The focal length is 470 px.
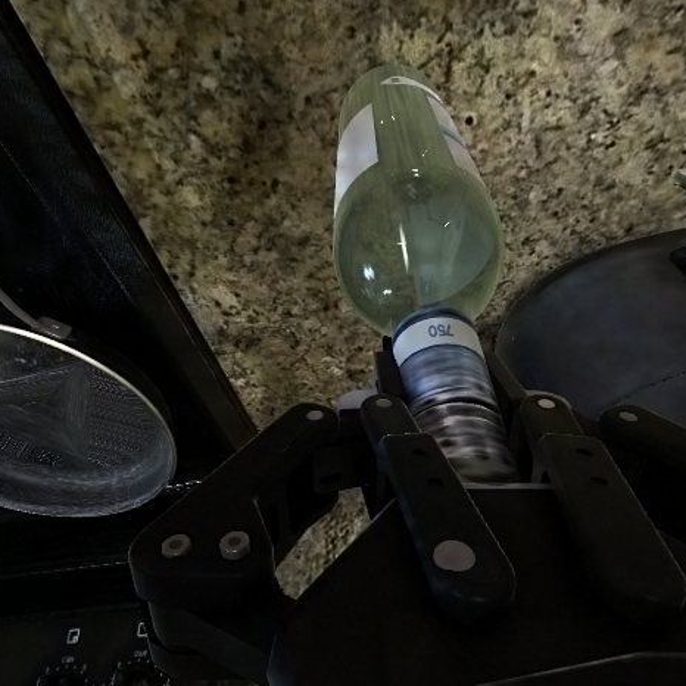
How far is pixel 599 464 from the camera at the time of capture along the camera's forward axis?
90 millimetres

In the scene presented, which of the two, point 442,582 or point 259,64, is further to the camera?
point 259,64

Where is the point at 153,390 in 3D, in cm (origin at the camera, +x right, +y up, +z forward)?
(-16.8, -4.3, 41.7)

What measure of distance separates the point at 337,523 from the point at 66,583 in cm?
30.7

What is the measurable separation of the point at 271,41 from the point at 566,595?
1.170 feet

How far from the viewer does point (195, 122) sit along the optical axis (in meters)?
0.354

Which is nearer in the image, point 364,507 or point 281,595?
point 281,595

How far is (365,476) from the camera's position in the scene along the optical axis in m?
0.123

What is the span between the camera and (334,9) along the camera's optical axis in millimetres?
311

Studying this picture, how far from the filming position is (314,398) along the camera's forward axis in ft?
1.791

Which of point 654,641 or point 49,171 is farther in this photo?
point 49,171

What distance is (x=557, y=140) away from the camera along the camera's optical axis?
0.363 m

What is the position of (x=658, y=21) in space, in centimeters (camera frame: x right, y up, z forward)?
(20.6, 21.0, 31.5)

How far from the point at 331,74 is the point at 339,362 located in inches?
10.75

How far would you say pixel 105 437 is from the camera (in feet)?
1.602

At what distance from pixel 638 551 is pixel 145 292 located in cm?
40.3

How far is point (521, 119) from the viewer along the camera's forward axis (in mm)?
353
